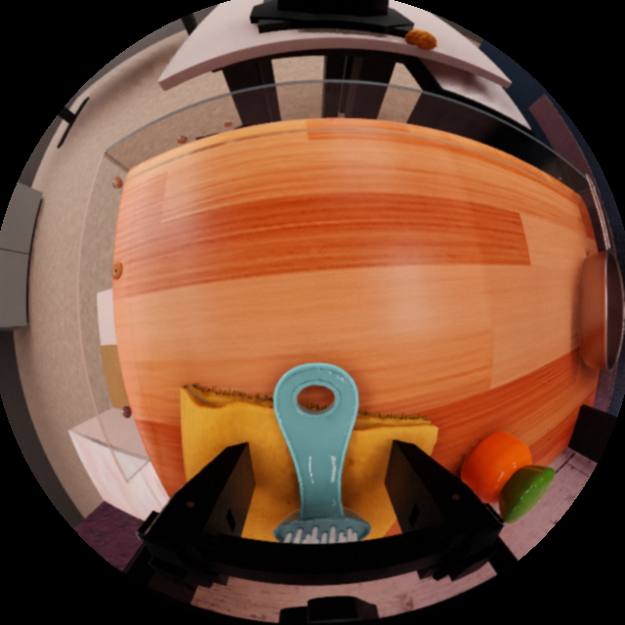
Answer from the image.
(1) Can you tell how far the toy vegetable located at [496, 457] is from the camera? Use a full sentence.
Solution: Relative to the camera, the toy vegetable located at [496, 457] sits at a depth of 0.06 m.
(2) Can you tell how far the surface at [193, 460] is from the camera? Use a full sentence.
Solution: Relative to the camera, the surface at [193, 460] sits at a depth of 0.07 m.
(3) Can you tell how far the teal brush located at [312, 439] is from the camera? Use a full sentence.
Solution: Relative to the camera, the teal brush located at [312, 439] sits at a depth of 0.07 m.
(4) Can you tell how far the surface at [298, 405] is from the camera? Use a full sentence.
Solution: Relative to the camera, the surface at [298, 405] sits at a depth of 0.07 m.
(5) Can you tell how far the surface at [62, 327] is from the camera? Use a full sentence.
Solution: Relative to the camera, the surface at [62, 327] sits at a depth of 0.55 m.
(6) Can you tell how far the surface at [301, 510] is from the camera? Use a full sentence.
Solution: Relative to the camera, the surface at [301, 510] sits at a depth of 0.06 m.
